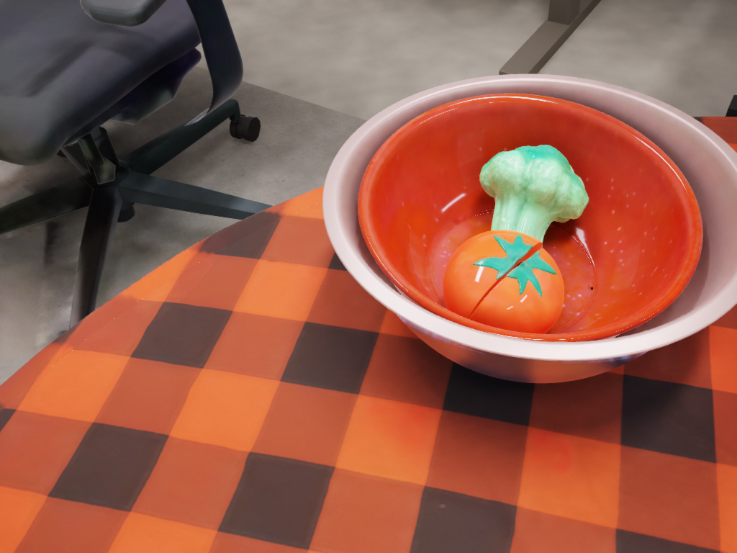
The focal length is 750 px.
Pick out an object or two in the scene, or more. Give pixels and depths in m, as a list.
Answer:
- green broccoli [541, 199]: 0.384 m

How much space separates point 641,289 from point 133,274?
1273 mm

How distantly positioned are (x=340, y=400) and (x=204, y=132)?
137.8cm

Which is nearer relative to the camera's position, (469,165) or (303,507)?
(303,507)

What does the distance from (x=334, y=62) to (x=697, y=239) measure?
5.856ft

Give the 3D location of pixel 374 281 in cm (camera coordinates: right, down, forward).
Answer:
(0.3, 0.2, 31.4)

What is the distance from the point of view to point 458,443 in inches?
13.59

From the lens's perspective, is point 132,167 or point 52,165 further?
point 52,165

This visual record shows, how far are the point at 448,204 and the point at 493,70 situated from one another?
1.623 m

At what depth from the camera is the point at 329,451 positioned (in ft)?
1.136

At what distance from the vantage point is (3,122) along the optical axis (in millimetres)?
1023

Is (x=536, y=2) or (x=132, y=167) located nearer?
(x=132, y=167)

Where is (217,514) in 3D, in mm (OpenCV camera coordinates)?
(-65, 103, 327)

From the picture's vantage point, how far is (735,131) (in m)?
0.497

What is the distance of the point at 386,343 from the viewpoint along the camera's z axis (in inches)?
15.31

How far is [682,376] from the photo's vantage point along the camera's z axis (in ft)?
1.193

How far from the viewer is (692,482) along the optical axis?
32.5 centimetres

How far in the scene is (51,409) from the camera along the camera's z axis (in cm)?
37.2
